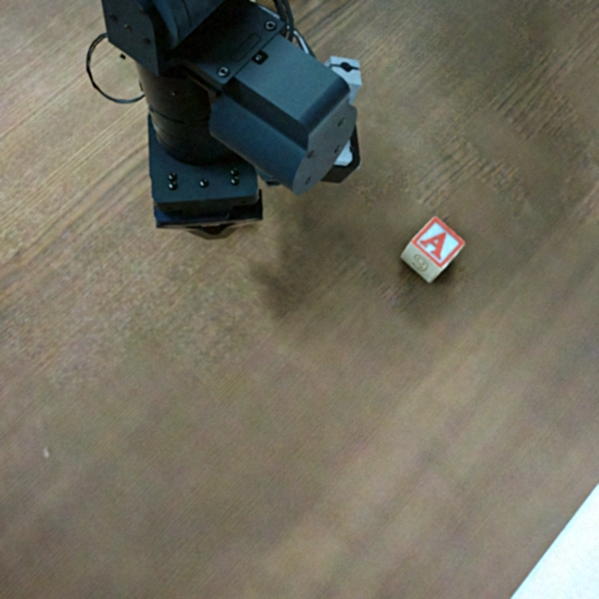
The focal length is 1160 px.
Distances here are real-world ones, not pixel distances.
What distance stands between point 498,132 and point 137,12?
42.8 cm

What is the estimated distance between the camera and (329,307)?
2.755ft

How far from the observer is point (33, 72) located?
0.862 meters

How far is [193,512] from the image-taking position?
774mm

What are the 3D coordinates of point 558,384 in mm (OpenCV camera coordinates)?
(190, 62, 850)

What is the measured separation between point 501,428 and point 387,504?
0.103 meters

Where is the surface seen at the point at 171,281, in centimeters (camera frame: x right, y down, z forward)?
(-9.1, -1.3, 82.6)

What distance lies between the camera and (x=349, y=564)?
78.0 cm

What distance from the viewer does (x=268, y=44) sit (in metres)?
0.597

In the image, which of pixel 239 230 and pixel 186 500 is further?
pixel 239 230

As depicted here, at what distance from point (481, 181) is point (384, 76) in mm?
114

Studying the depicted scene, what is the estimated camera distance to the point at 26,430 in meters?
0.773

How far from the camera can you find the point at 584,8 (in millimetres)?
969

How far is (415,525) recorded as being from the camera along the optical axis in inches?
31.37

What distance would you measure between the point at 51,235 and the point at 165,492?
20.0 cm

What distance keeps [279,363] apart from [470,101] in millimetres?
271

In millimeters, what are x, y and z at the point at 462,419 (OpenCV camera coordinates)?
(117, 86, 829)

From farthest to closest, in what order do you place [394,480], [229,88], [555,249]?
[555,249], [394,480], [229,88]

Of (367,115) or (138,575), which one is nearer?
(138,575)

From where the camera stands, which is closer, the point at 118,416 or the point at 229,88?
the point at 229,88

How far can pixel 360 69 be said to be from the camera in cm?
91.2

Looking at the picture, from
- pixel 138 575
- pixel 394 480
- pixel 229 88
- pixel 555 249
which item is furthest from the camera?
pixel 555 249

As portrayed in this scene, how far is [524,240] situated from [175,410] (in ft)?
0.978
